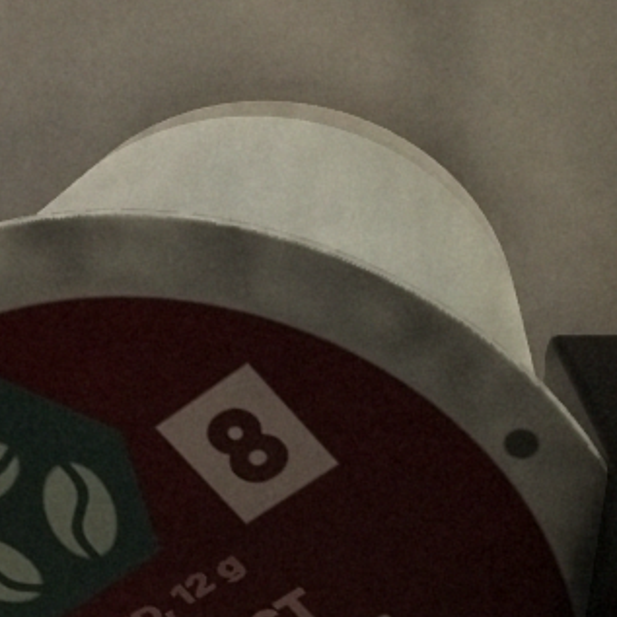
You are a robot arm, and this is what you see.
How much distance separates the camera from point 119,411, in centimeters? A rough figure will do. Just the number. 7
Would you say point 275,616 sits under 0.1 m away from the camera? Yes
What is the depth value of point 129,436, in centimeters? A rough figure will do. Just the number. 7
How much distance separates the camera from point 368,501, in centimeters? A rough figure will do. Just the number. 7
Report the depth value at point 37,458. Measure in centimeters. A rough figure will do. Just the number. 7
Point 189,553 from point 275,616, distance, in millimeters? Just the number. 5
